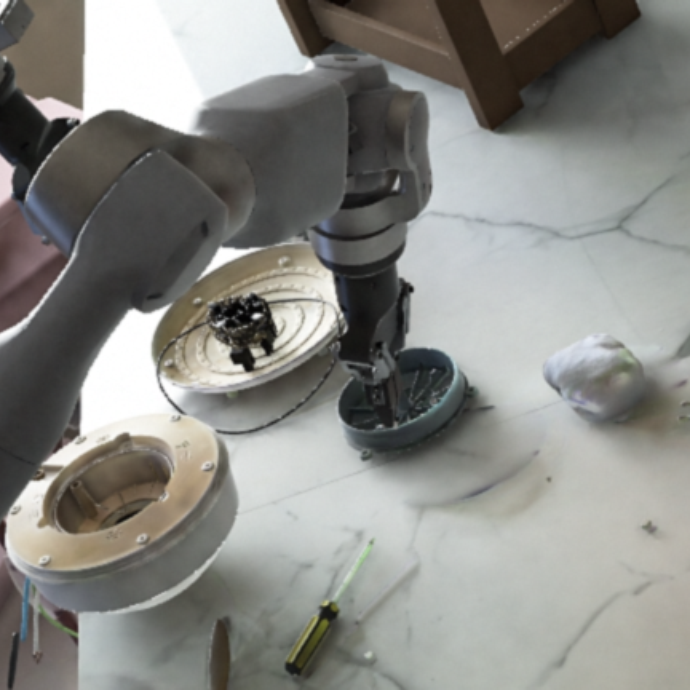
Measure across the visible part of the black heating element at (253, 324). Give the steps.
Actual size: about 5.0 cm
Edges: (221, 341), (273, 315)
Size in pixels = sqrt((273 - 221)^2 + (341 - 315)^2) = 58 px
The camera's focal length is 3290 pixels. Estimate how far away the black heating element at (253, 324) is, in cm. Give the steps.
Depth = focal length * actual size / size in pixels = 3290 * 5.0 / 58 = 283.6 cm
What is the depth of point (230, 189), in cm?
213.4
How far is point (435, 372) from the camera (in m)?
2.727
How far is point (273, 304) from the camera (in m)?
2.924
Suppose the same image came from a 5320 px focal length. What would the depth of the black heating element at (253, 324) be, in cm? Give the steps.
Depth = focal length * actual size / size in pixels = 5320 * 5.0 / 58 = 458.6 cm
